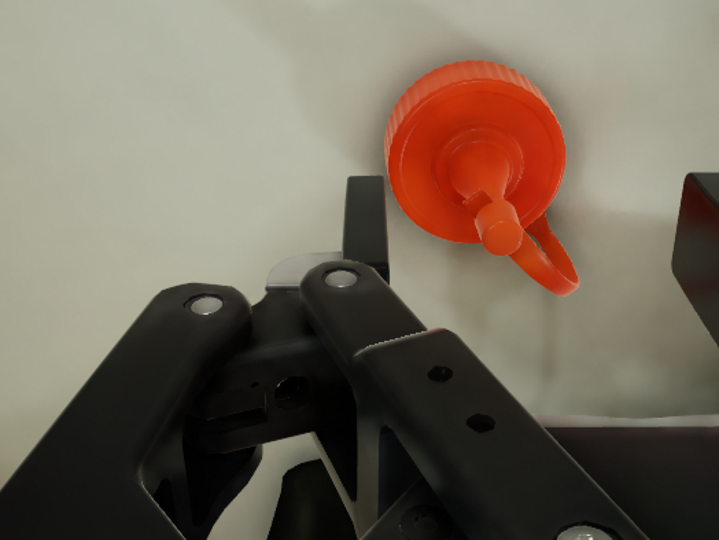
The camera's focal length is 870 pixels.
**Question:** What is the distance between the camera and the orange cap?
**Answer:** 19.3 cm

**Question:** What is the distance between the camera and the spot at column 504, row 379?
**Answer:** 24.3 cm

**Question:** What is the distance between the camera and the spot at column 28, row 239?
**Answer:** 22.6 cm

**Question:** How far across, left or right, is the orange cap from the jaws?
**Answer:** 0.7 cm to the left

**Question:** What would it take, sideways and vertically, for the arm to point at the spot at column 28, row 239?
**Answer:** 11.9 cm to the left, 3.1 cm down

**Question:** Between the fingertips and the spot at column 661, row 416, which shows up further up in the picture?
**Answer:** the fingertips

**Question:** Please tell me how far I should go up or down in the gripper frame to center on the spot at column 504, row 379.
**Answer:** 7.5 cm down

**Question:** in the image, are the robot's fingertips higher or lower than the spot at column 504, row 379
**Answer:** higher

